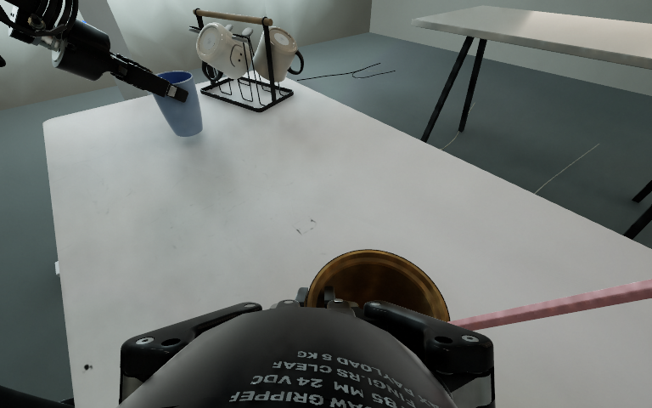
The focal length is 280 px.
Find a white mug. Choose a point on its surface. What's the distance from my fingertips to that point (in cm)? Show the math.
Where the fingertips would meet: pixel (316, 302), depth ≈ 18.7 cm
White mug: pixel (282, 63), depth ≈ 66.8 cm
Ahead = object depth - fingertip depth = 66.8 - 18.7 = 48.1 cm
Right of the fingertips ≈ -9.9 cm
Down from the fingertips ≈ -40.5 cm
Distance = √(ahead² + right² + down²) = √(48.1² + (-9.9)² + (-40.5)²) = 63.7 cm
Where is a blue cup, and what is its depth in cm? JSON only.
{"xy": [173, 114], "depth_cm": 51.5}
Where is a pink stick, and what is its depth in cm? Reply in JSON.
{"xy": [486, 320], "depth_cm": 12.8}
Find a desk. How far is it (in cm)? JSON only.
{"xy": [626, 51], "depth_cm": 93.3}
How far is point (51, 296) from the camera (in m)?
1.113
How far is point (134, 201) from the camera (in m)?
0.440
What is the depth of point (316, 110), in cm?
68.3
